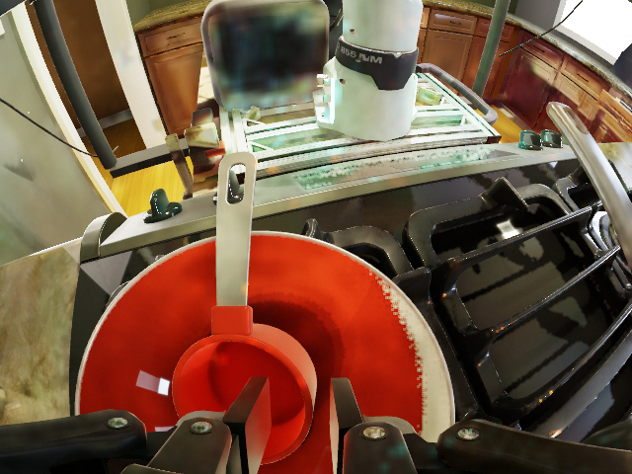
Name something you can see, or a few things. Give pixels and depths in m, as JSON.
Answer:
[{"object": "stove knob", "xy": [157, 198], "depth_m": 0.269}, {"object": "grate", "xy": [564, 413], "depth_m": 0.123}]

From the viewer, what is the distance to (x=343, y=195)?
27.5cm

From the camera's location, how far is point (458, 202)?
0.23 metres

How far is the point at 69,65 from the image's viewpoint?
11.63 inches

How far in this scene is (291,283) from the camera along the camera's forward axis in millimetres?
124

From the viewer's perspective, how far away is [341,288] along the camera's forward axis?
0.12 meters

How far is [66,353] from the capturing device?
0.17 m

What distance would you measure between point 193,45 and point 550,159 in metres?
1.70

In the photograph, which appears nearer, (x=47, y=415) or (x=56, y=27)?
(x=47, y=415)

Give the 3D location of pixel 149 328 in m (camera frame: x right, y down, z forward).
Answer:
(-0.069, 0.038, 0.105)

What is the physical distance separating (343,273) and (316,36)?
1.561 ft

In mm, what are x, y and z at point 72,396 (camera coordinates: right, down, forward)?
(-194, 127, 153)

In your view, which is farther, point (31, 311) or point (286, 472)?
point (31, 311)

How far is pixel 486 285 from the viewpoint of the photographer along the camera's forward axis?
21.7 cm

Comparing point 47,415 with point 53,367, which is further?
point 53,367

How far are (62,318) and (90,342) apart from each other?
196 mm

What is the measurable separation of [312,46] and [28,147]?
0.66 meters

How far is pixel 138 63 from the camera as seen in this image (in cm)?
118.0
